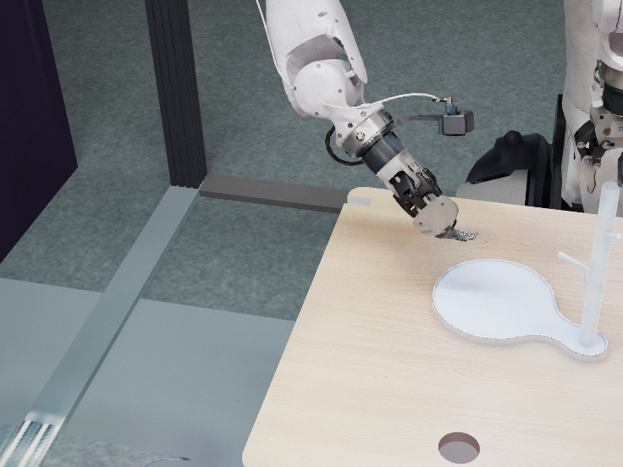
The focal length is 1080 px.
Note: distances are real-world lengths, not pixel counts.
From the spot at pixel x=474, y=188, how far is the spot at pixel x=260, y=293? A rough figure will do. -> 2 ft.
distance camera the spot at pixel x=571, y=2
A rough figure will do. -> 5 ft.
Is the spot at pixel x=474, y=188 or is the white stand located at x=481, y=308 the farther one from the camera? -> The spot at pixel x=474, y=188.
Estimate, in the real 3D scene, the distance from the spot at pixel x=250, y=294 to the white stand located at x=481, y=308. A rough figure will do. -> 4 ft.
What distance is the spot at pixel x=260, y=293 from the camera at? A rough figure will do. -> 8 ft.
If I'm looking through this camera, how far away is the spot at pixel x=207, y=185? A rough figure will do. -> 9 ft.
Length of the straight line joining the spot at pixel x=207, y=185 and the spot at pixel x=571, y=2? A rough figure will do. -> 5 ft.
